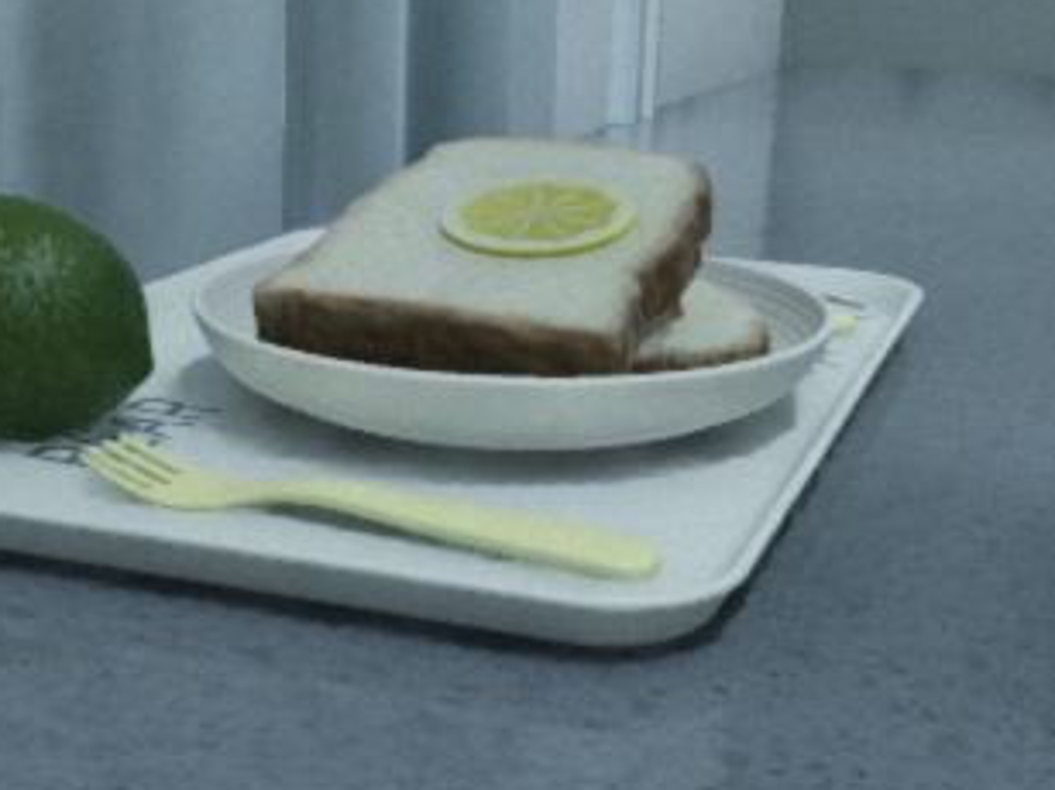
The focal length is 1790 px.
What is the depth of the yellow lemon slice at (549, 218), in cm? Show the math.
Real span ≈ 5.8 cm
Edge pixels: (437, 218), (635, 218)
Span in the image = 635 − 437 = 198 px
Depth = focal length × real span / span in the image = 1790 × 5.8 / 198 = 52.4 cm
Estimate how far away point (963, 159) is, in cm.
111.1
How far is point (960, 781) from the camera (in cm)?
33.5
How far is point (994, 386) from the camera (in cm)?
60.4
